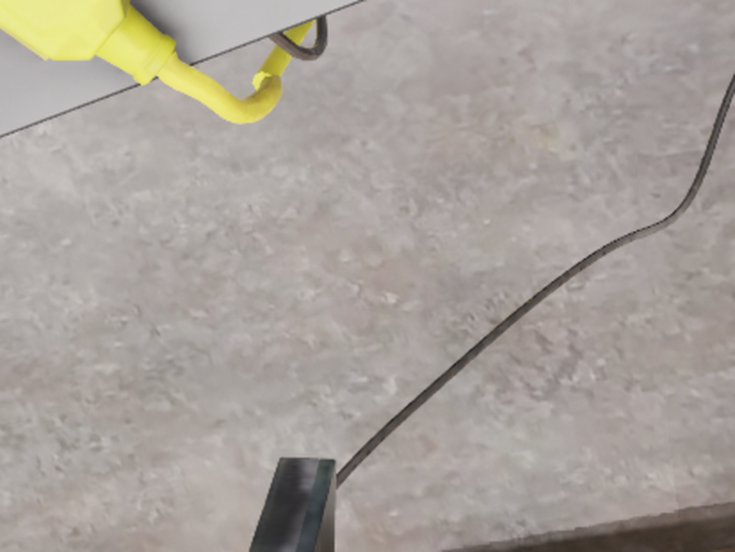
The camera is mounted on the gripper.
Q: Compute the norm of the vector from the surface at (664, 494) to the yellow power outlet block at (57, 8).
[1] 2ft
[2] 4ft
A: 2
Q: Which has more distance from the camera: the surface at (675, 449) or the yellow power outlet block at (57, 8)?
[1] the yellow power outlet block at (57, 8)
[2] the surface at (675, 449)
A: 2
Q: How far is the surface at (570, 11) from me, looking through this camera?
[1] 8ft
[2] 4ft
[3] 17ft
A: 2
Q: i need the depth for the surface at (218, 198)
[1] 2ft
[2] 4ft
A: 2
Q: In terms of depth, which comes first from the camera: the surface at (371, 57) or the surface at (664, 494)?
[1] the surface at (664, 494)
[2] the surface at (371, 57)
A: 2
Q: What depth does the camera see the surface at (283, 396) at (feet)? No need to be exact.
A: 5ft.
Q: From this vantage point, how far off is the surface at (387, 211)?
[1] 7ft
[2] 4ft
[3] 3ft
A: 2
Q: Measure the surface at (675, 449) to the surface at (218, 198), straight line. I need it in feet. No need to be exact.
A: 2ft.
